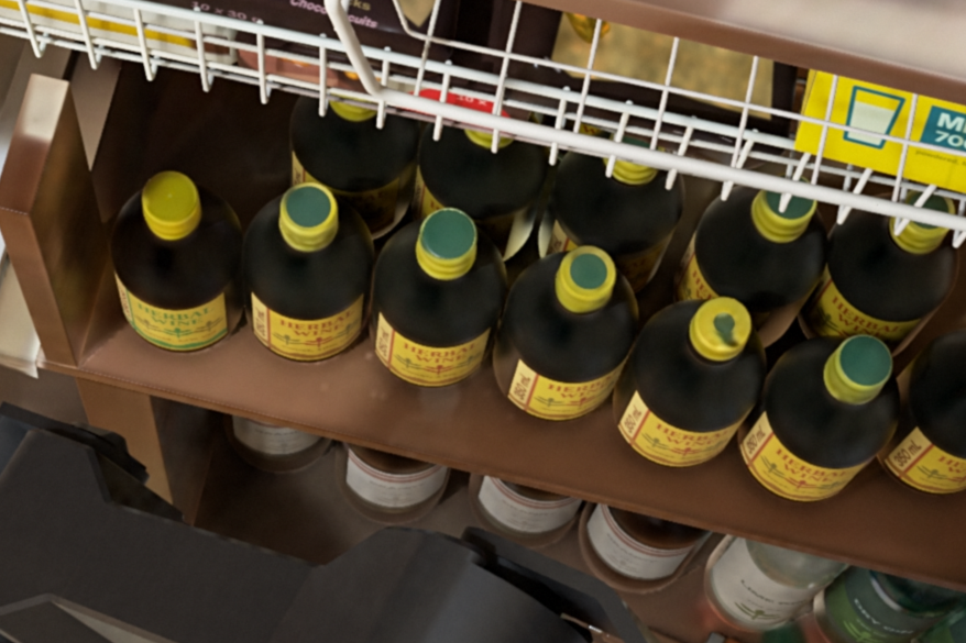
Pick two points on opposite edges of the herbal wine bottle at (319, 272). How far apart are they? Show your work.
Actual size ≈ 6.6 cm
Opposite edges: (242, 272), (372, 272)
Apparent size = 372 − 242 = 130 px
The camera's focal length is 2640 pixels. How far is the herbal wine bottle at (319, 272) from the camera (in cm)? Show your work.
Depth = focal length × actual size ÷ apparent size = 2640 × 6.6 ÷ 130 = 134.0 cm
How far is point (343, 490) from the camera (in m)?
1.884
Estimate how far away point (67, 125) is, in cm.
120.0
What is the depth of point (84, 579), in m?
0.866
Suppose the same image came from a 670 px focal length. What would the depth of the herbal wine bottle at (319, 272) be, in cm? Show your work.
Depth = focal length × actual size ÷ apparent size = 670 × 6.6 ÷ 130 = 34.0 cm
